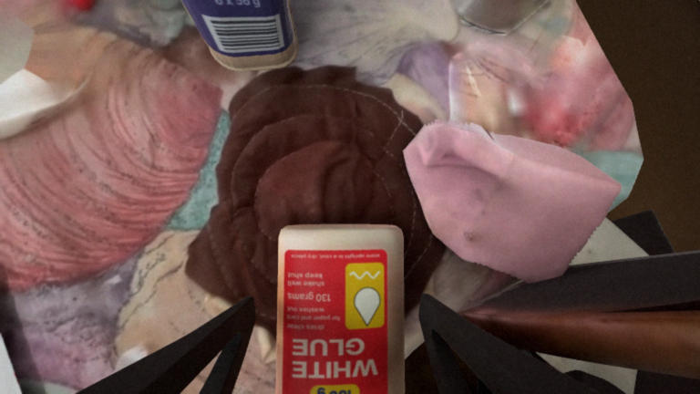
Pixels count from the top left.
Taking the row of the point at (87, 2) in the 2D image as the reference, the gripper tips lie below it.
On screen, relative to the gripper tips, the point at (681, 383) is lower.
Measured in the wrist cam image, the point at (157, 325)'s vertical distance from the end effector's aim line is 2.2 cm down.
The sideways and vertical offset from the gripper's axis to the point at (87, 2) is 15.7 cm to the left and 15.8 cm up.
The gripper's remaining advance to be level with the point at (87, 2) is 8.5 cm.
